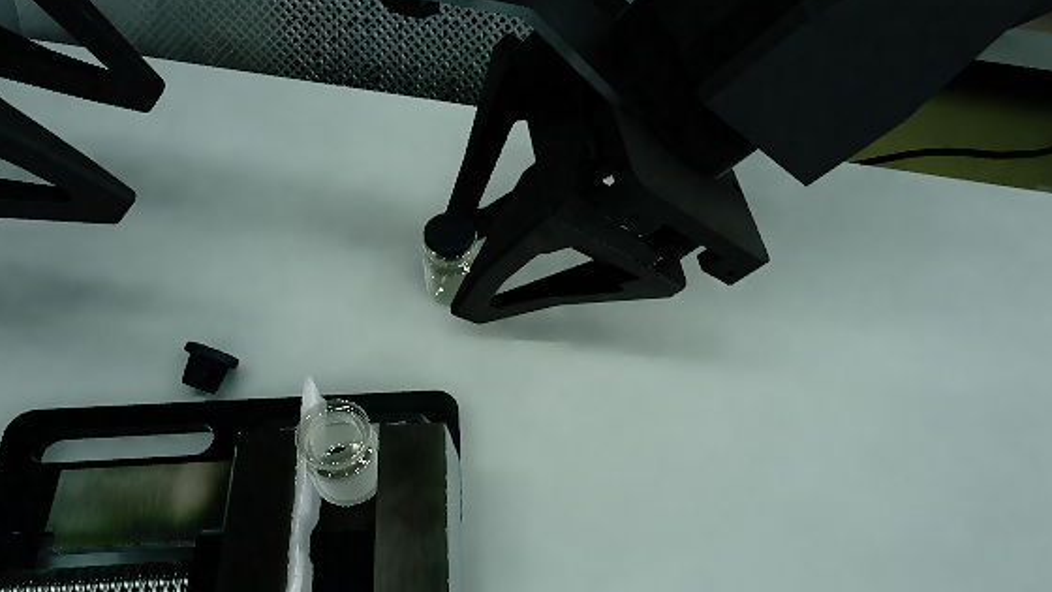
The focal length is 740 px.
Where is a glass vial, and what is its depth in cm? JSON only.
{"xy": [331, 451], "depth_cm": 22.9}
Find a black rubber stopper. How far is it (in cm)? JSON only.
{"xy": [201, 359], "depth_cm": 25.8}
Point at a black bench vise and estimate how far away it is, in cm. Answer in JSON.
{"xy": [185, 506], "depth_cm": 21.9}
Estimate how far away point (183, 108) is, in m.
0.346
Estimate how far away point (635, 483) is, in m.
0.257
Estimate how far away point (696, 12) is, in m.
0.182
